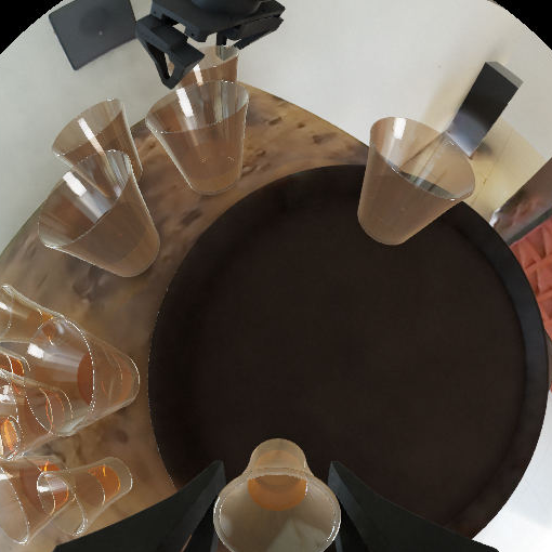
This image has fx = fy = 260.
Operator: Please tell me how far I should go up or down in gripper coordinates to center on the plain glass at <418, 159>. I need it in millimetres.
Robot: 171 millimetres up.
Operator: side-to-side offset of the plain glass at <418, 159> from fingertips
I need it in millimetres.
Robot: 111 millimetres right.
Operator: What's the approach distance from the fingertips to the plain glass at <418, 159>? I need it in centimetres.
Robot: About 10 centimetres.
